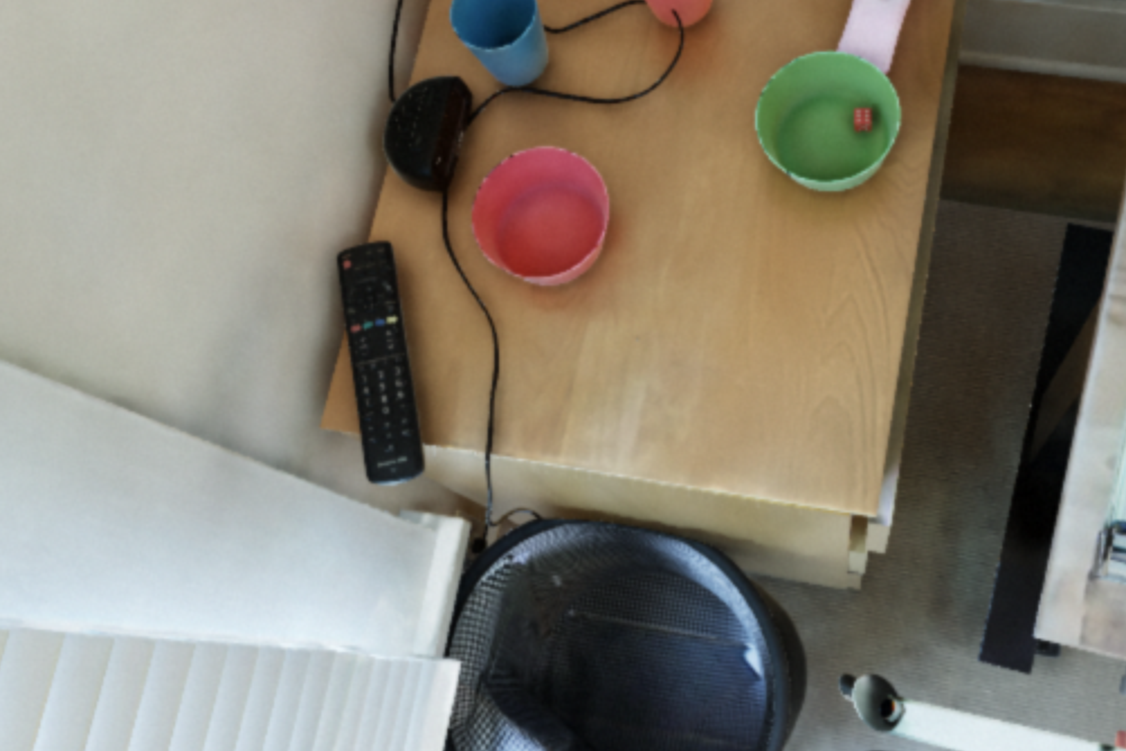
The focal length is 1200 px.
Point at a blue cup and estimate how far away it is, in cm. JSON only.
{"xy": [491, 3], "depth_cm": 106.6}
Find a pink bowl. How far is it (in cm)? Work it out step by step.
Location: (518, 205)
Edges: (540, 146), (540, 285)
Span in the image = 285 - 146 = 139 px
Actual span ~ 12.3 cm
Distance = focal length * actual span / span in the image = 1200 * 12.3 / 139 = 106.2 cm
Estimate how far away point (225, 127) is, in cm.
86.9
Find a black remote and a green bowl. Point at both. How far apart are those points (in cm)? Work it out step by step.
Black remote: at (401, 444), depth ~ 99.7 cm
Green bowl: at (819, 127), depth ~ 104.5 cm
Offset in the image plane ~ 44.8 cm
Depth offset = 104.5 - 99.7 = 4.8 cm
Straight-line distance = sqrt(offset in the image plane**2 + depth offset**2) = sqrt(44.8**2 + 4.8**2) = 45.1 cm
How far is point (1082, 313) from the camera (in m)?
1.611
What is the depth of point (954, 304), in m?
1.776
